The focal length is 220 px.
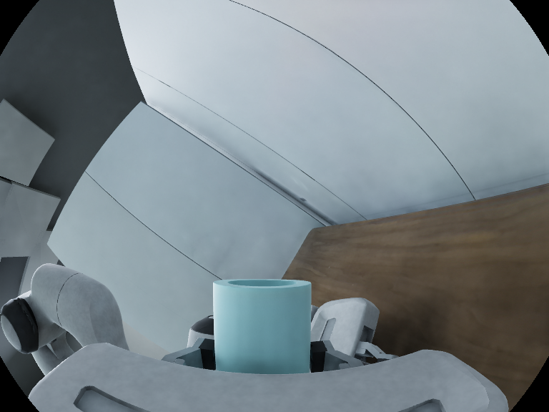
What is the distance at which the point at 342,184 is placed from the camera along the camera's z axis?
600mm

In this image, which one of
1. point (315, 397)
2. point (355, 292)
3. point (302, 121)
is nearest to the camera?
point (315, 397)

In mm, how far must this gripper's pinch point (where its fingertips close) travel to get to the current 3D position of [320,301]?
382

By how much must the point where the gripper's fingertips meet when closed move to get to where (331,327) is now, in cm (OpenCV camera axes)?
(7.8, 4.9, 10.2)

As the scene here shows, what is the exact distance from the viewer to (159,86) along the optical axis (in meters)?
0.632

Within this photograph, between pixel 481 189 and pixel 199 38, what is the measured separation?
68.2 cm

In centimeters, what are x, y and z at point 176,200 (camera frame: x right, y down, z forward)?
(-36.9, -2.0, 75.8)

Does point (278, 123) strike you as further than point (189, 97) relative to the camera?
No

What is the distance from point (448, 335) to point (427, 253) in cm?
14.1

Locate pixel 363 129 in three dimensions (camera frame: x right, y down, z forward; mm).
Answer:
(176, -152, 384)

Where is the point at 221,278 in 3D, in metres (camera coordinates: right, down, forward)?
(-0.198, 0.270, 0.754)

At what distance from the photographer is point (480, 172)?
265mm

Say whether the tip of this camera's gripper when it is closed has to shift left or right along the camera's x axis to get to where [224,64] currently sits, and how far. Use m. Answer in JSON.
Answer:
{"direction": "left", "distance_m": 0.107}

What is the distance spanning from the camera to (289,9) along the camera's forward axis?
0.233 meters

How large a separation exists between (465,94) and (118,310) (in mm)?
619

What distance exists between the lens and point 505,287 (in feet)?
0.408

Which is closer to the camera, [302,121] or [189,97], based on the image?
[302,121]

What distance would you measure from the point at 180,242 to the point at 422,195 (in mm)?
781

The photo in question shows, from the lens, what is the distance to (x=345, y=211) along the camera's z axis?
2.405ft

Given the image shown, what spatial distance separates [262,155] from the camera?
71.3 centimetres

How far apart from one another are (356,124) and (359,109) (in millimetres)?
38

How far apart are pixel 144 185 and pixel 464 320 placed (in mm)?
951

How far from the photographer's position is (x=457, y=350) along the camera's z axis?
0.137 meters

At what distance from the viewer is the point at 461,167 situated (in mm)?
294

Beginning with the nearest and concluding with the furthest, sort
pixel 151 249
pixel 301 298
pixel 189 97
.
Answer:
pixel 301 298 < pixel 189 97 < pixel 151 249

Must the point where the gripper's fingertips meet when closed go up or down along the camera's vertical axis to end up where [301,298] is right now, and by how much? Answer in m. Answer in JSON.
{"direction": "up", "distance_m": 0.050}

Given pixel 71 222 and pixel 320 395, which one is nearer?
pixel 320 395
